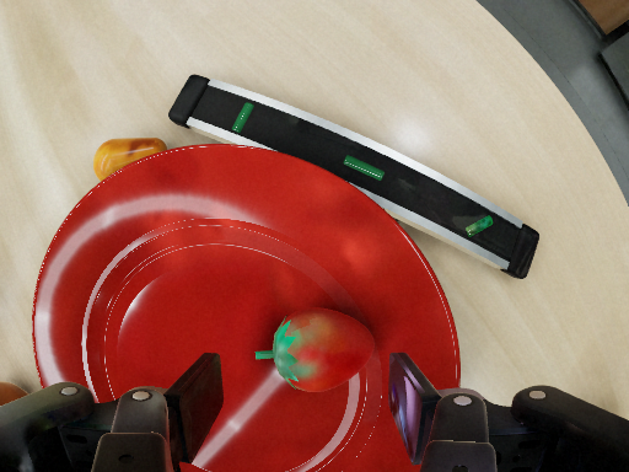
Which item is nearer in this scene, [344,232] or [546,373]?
[344,232]

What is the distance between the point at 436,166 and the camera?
0.173 metres

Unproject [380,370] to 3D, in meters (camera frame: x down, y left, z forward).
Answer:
(0.073, -0.036, 0.158)

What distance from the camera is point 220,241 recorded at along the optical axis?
164 millimetres

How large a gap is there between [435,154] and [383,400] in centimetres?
14.4

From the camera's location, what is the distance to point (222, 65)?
0.174m

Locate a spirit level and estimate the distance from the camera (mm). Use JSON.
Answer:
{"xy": [468, 231], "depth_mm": 159}

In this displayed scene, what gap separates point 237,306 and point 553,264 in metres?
0.206

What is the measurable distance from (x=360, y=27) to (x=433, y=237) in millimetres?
142

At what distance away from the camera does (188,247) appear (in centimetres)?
16.5

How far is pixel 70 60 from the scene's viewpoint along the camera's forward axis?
17.4 cm

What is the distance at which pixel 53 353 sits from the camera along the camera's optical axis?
146mm

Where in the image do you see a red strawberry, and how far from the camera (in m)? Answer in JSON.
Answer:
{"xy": [324, 354], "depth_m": 0.125}

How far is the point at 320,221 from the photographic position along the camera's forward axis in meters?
0.151

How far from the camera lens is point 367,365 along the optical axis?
0.533 ft

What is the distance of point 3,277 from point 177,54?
228 mm

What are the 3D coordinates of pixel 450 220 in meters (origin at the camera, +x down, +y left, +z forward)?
(-0.008, -0.073, 0.160)

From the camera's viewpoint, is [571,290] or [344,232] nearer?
[344,232]

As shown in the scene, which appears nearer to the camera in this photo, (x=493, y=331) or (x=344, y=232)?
(x=344, y=232)
